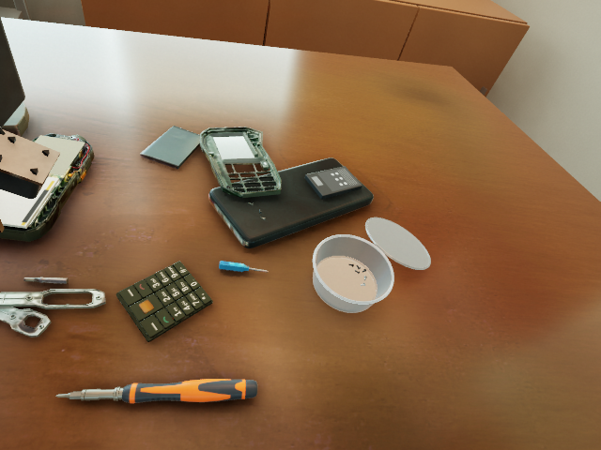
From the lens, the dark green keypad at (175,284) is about 11.2 inches away.
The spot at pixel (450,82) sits 28.0 inches from the camera.
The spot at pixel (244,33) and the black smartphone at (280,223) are 35.4 inches apart.
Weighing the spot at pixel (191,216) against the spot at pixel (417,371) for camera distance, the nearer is the spot at pixel (417,371).
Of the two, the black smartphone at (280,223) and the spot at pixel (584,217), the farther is the spot at pixel (584,217).
